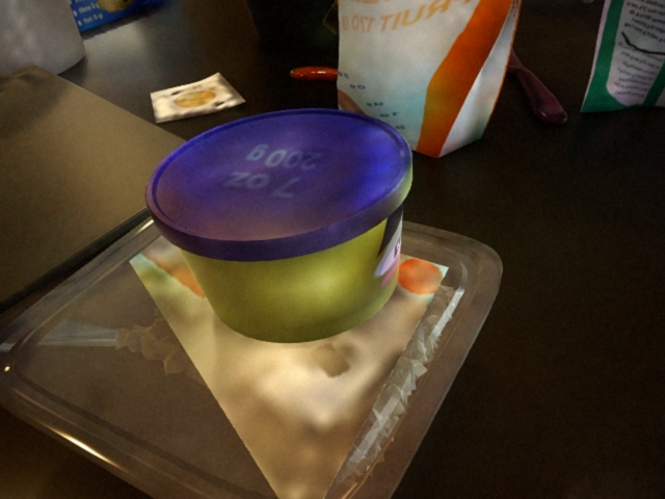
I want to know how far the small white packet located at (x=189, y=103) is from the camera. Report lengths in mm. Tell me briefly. 474 mm from the camera.
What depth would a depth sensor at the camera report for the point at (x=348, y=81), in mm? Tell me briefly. I'd say 352 mm.
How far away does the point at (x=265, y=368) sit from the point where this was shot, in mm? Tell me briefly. Around 173 mm.
